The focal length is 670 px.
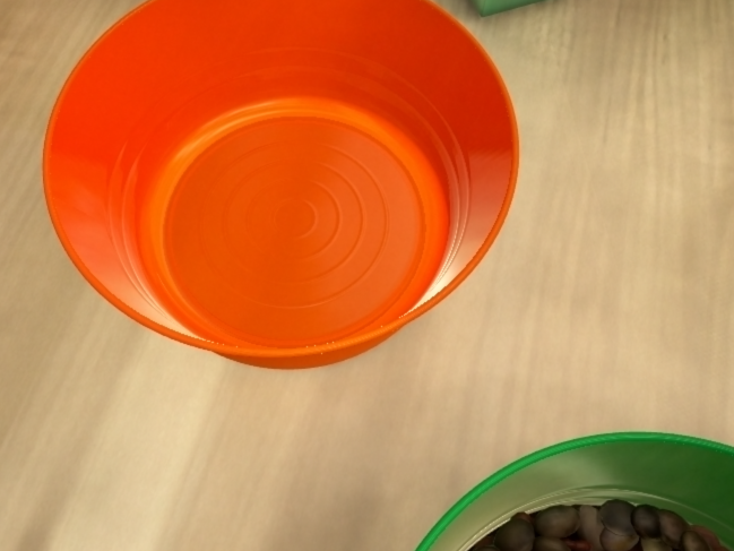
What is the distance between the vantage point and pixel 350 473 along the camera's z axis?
18.1 cm

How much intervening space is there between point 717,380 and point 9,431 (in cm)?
20.1

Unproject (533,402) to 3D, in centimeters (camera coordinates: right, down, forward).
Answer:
(4.7, 3.6, 19.1)

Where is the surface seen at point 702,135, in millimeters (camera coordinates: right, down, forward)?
(115, -48, 232)

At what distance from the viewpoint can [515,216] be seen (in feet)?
0.709

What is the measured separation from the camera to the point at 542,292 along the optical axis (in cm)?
20.5

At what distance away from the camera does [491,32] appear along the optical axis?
24.9cm

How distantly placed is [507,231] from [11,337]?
0.507ft

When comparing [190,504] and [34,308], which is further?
[34,308]

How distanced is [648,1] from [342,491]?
0.699 feet

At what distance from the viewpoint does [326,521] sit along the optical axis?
0.578 ft

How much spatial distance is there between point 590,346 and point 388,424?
6.4 cm

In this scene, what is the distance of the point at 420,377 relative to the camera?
19.3cm

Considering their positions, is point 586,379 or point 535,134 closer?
point 586,379

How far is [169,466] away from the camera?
0.181 metres

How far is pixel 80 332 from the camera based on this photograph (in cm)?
19.6

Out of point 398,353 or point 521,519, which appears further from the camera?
point 398,353

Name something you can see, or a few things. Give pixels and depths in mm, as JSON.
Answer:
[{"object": "orange bowl", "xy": [230, 217], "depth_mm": 208}, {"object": "coffee bean", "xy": [611, 541], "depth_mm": 155}]
